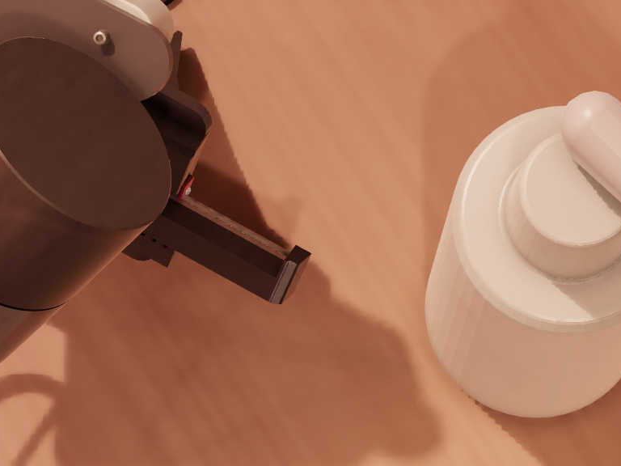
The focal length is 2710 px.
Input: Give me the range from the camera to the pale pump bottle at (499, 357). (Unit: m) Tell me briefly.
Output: Depth: 0.799 meters.
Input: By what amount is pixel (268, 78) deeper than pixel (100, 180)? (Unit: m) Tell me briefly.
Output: It's 0.205 meters deeper.
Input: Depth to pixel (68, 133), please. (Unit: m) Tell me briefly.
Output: I'd say 0.702 meters.
